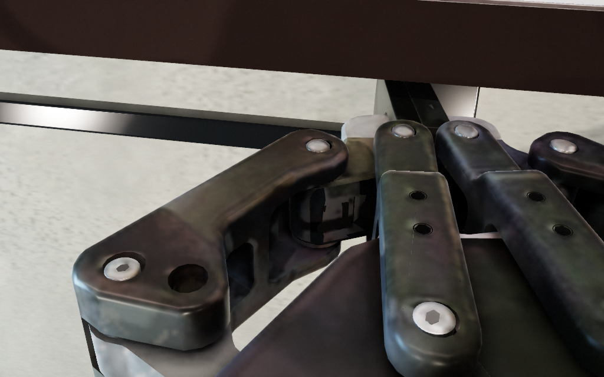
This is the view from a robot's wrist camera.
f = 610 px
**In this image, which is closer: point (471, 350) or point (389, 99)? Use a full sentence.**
When point (471, 350) and point (389, 99) are compared by distance to the camera, the closer is point (471, 350).

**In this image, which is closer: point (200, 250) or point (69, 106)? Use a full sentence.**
When point (200, 250) and point (69, 106) are compared by distance to the camera, the closer is point (200, 250).

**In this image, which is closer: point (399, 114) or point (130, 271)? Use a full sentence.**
When point (399, 114) and point (130, 271) are compared by distance to the camera, the closer is point (130, 271).

